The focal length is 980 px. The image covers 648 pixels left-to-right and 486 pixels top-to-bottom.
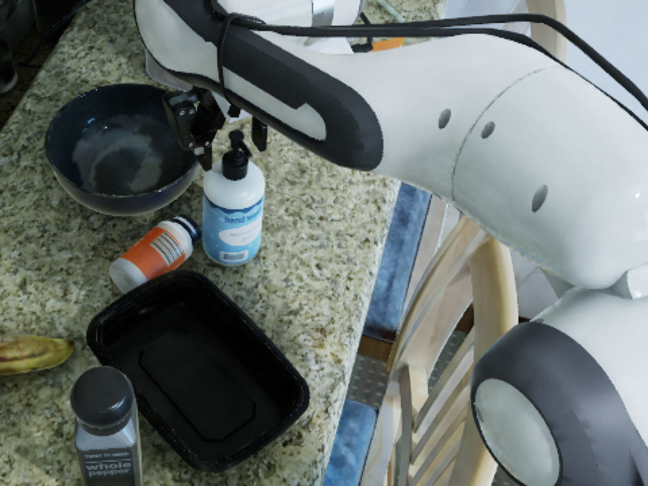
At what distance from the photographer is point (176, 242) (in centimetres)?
107.6

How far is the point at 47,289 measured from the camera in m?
1.075

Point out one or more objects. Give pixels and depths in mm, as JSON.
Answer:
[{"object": "black tray", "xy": [170, 335], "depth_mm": 1051}, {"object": "white blue pump bottle", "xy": [227, 243], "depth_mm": 1083}, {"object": "dark blue bowl", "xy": [104, 162], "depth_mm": 1186}]

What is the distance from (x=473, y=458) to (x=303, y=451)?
17.0 cm

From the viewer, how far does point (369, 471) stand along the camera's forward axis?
1.349 metres

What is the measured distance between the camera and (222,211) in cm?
104.2

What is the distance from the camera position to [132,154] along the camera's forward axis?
3.930 feet

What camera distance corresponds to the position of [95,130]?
120.0cm

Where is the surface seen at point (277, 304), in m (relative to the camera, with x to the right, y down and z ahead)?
(-0.052, 0.069, 1.095)

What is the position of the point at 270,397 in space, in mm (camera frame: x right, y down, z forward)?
(-56, 161, 1020)

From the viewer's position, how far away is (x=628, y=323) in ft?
1.779

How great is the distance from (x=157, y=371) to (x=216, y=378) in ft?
0.205

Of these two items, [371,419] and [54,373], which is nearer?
[54,373]

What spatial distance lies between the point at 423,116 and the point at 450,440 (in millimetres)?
585

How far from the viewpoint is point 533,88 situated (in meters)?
0.568

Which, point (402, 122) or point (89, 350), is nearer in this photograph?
point (402, 122)

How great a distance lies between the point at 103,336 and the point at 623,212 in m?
0.633
